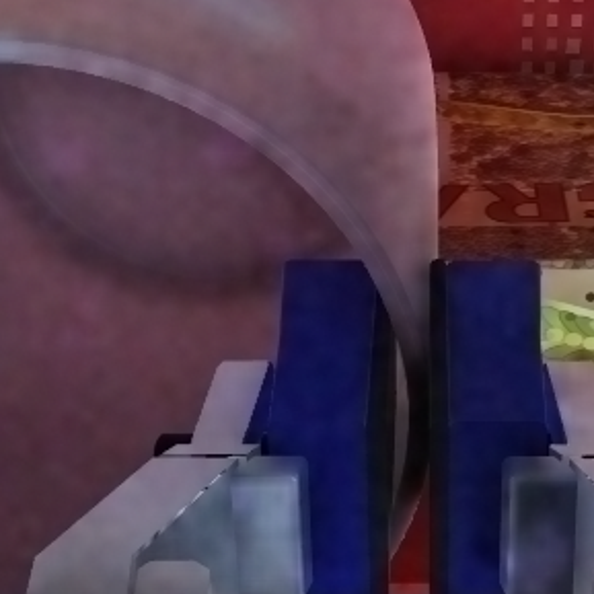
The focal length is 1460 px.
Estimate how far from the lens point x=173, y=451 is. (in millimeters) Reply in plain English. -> The distance from the camera to point x=173, y=451 is 131 millimeters.
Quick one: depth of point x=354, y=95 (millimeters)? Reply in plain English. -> Point x=354, y=95 lies at roughly 157 millimeters from the camera.
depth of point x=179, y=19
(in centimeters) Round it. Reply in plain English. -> The camera sees point x=179, y=19 at a depth of 14 centimeters.
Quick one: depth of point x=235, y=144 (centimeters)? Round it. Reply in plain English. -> The range from the camera to point x=235, y=144 is 24 centimeters.
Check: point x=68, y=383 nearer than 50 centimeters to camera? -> yes
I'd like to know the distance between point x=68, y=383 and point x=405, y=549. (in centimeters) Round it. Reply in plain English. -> Going straight from point x=68, y=383 to point x=405, y=549 covers 13 centimeters.
